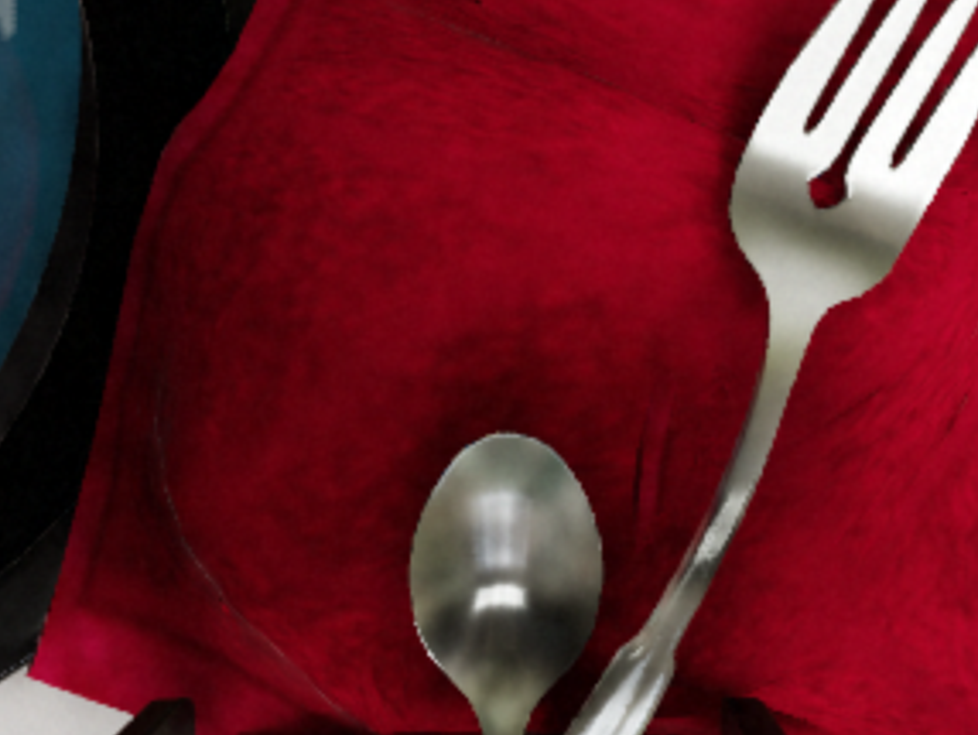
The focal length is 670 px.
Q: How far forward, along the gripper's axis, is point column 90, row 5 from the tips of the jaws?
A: 0.015 meters
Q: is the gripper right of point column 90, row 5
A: Yes
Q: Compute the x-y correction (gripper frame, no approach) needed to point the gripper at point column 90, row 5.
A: 0.074 meters to the left and 0.132 meters up
